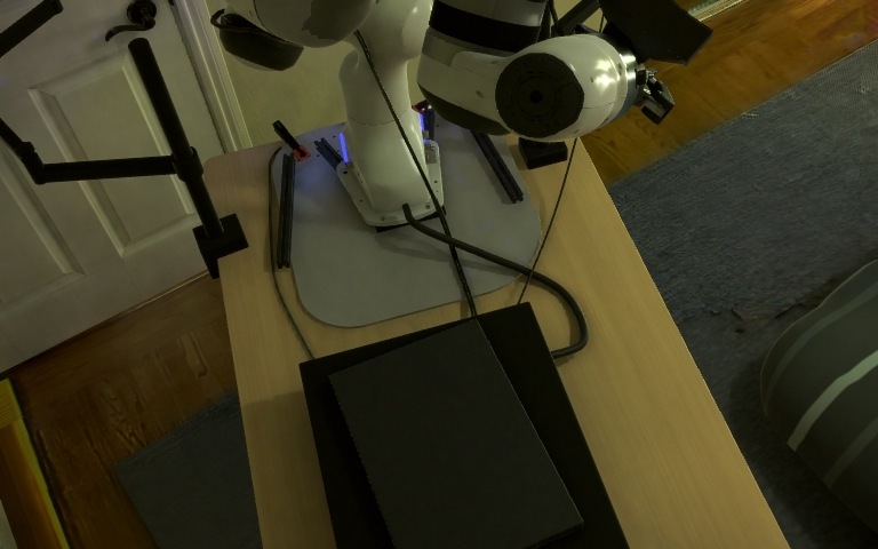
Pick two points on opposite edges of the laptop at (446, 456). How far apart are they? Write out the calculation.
Physical size ≈ 22.8 cm
Endpoints: (370, 486), (531, 423)
Size in pixels = √((531 - 370)² + (486 - 423)²) = 173 px
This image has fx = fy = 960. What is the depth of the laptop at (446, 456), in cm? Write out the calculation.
Depth = focal length · physical size / size in pixels = 960 · 22.8 / 173 = 126.5 cm
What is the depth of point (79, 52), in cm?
208.0
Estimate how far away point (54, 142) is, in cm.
219.9
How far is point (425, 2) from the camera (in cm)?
140.2
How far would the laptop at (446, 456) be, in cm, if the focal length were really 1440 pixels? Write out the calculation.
Depth = focal length · physical size / size in pixels = 1440 · 22.8 / 173 = 189.8 cm
